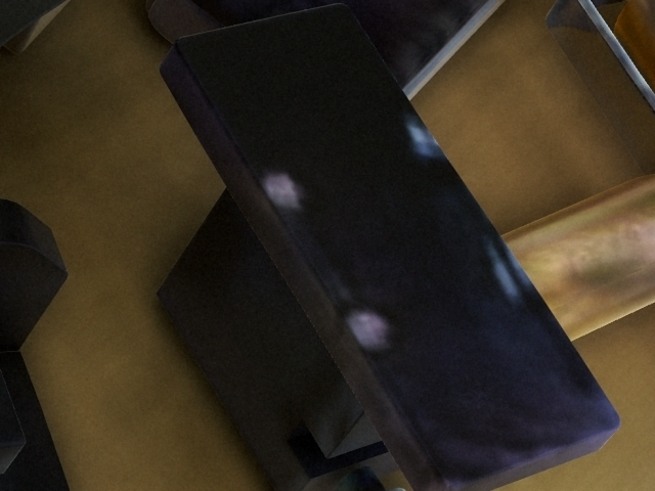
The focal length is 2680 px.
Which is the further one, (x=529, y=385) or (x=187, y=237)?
(x=187, y=237)

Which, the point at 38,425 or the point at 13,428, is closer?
the point at 13,428

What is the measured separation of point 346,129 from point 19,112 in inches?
2.88

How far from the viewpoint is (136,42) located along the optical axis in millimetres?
569

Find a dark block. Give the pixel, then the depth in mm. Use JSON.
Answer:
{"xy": [345, 181], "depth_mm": 504}

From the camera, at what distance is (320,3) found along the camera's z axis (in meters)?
0.568

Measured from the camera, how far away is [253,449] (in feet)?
1.687

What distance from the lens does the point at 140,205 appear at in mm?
542

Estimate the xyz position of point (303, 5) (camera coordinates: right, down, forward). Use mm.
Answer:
(-5, -51, 566)

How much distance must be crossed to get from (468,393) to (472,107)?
130 millimetres

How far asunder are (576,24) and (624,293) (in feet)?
0.247

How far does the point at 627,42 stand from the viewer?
615 millimetres

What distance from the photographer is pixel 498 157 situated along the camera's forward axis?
59.6 cm

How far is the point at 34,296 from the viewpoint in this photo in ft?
1.556

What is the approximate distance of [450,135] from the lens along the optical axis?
1.946 feet

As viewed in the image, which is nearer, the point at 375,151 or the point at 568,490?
the point at 375,151

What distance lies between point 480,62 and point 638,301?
8.3 cm

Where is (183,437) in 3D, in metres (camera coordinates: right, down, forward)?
(-0.027, 0.037, 0.511)
